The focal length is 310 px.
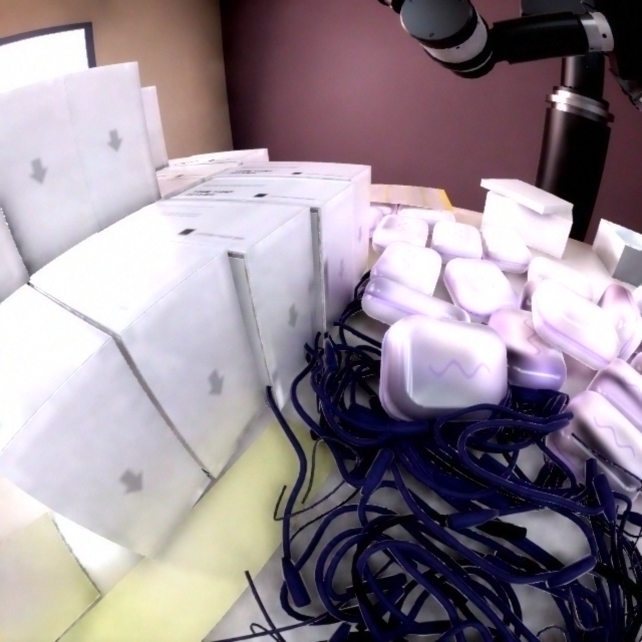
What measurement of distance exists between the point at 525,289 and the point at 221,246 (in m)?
0.207

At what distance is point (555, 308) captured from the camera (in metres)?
0.134

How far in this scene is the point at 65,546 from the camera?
0.084m

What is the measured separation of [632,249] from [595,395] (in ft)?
0.819

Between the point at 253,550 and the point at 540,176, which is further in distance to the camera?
the point at 540,176

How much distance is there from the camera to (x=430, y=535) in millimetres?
86

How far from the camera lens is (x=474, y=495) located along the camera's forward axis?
0.088 m

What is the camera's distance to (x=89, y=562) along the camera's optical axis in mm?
83

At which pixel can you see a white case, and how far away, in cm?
(437,372), 12.0 cm

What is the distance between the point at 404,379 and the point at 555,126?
0.680m

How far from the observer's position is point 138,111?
0.127m

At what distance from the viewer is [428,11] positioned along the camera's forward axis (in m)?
0.158

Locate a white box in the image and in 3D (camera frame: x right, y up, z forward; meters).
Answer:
(155, 307), at (-0.045, 0.004, 0.078)

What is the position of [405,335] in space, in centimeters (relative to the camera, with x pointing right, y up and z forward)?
(3.4, -0.6, 12.3)

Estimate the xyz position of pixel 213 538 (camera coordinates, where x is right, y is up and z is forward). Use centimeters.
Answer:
(-4.4, -8.8, 10.1)

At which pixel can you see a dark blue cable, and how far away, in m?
(367,604), 0.066 m

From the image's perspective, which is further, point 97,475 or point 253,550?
point 253,550

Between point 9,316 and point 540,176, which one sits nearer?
point 9,316

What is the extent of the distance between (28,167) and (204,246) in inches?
3.94

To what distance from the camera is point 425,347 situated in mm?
122
